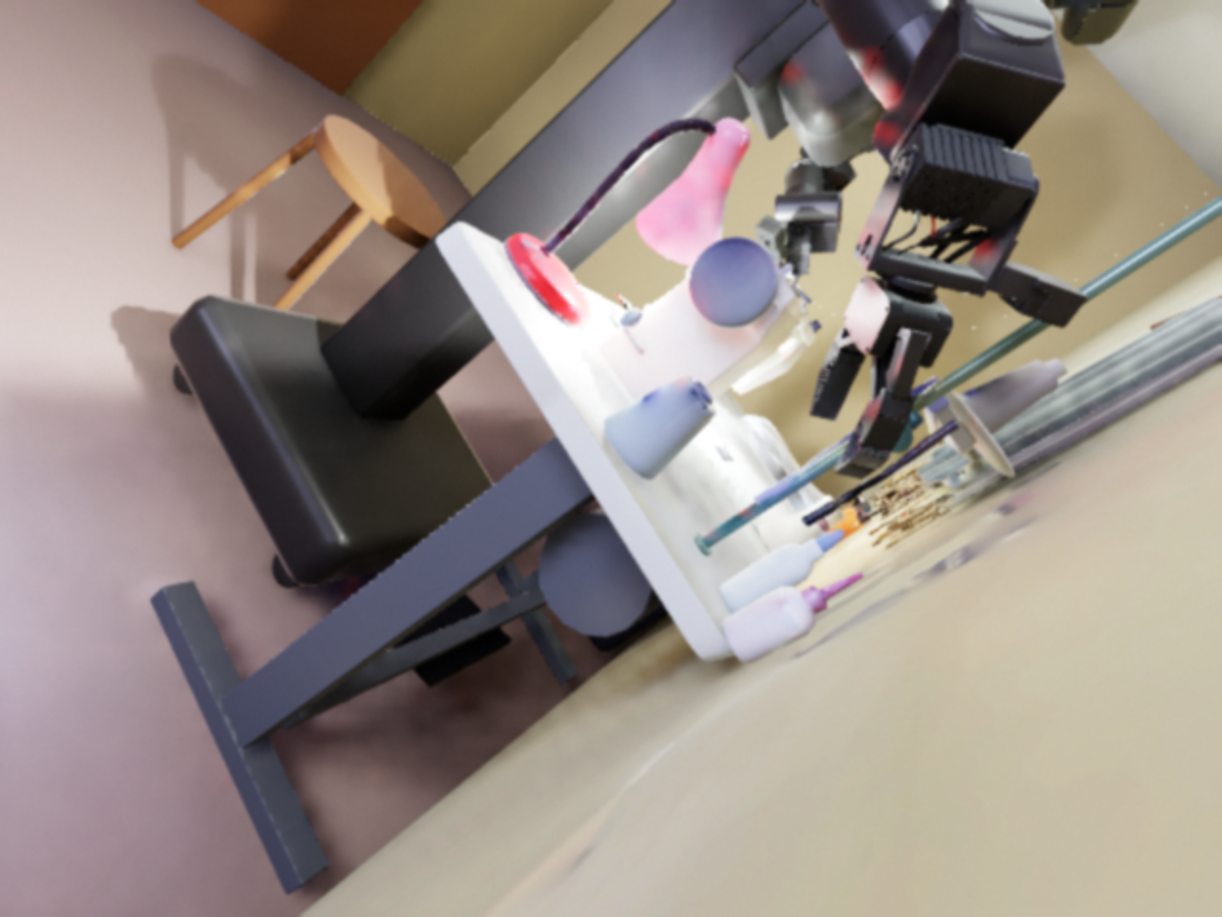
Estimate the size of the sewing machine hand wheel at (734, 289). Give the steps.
True size ≈ 10.1 cm
Endpoints: (734, 236), (734, 328)
Size in the image = 328 - 236 = 92 px
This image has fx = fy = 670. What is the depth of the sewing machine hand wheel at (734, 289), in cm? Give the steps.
Depth = focal length · true size / size in the image = 670 · 10.1 / 92 = 73.6 cm
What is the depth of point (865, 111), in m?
0.984
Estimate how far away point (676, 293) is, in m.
0.828
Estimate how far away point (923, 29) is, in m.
0.517
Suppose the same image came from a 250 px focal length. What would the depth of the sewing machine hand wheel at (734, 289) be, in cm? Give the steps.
Depth = focal length · true size / size in the image = 250 · 10.1 / 92 = 27.4 cm
